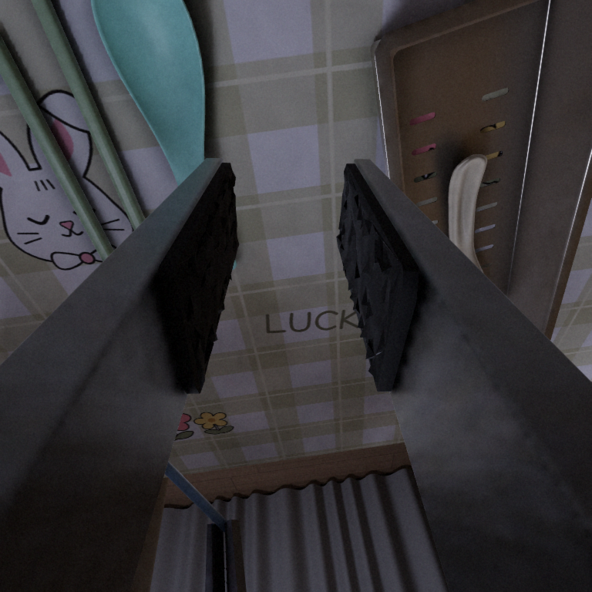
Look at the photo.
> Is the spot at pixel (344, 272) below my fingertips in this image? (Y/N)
Y
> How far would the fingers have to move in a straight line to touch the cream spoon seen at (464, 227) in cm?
About 16.6 cm
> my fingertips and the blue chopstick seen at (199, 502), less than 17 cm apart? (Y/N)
N
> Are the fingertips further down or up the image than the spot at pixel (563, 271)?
Up
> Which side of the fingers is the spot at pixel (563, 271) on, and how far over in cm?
Right: 15.6 cm
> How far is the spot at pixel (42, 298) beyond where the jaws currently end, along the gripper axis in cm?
About 10.4 cm
